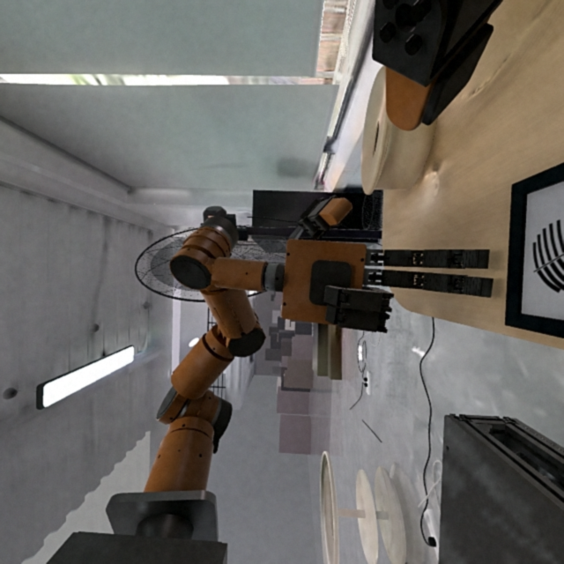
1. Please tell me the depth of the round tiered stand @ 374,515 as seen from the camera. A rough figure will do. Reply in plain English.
The range from the camera to the round tiered stand @ 374,515 is 146cm.
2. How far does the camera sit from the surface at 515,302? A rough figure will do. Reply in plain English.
The distance from the camera to the surface at 515,302 is 28cm.
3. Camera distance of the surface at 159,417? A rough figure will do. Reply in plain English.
The image puts the surface at 159,417 at a depth of 71cm.
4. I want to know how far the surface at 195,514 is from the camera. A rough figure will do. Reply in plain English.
The depth of the surface at 195,514 is 51cm.
